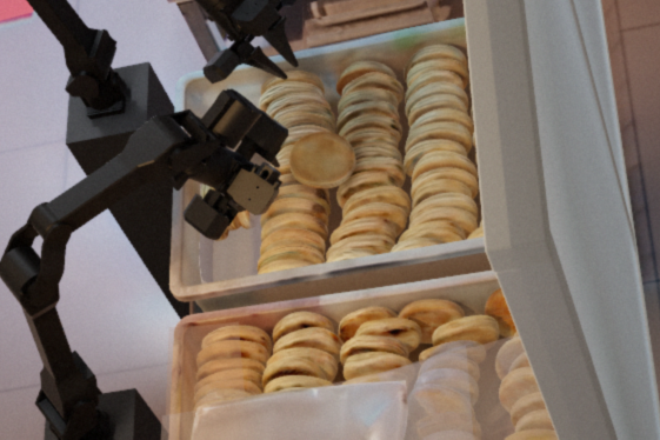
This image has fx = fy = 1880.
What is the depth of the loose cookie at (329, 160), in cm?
275.0
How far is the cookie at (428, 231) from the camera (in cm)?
270.5
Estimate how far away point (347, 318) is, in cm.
263.1
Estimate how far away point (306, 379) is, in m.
2.596
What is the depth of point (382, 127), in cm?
283.1
